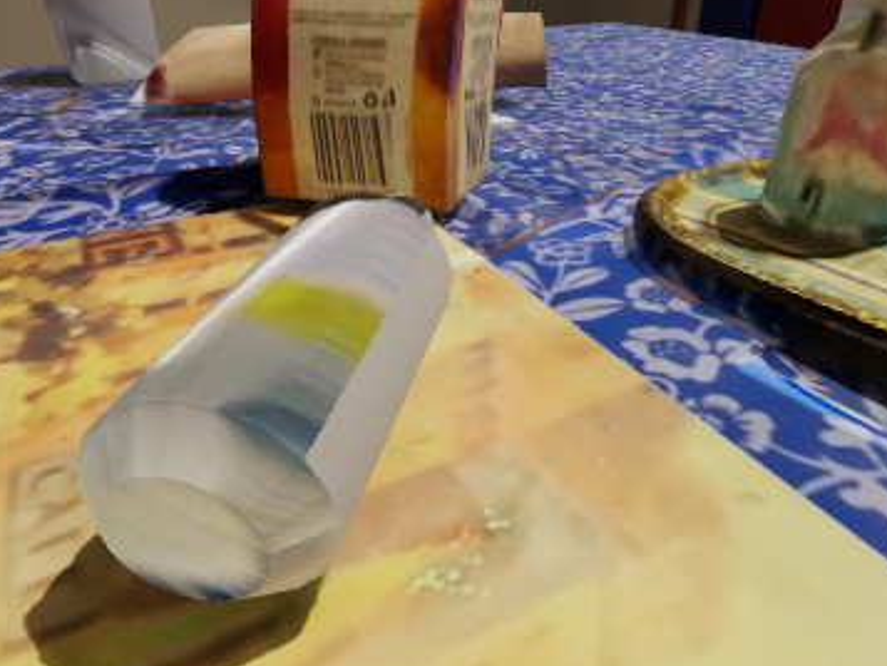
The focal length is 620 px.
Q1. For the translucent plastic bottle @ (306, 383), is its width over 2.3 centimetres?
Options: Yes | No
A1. Yes

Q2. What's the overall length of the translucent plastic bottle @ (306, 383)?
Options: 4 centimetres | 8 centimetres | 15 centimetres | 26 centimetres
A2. 8 centimetres

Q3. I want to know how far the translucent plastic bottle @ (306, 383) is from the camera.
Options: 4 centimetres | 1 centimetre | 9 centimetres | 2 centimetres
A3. 9 centimetres

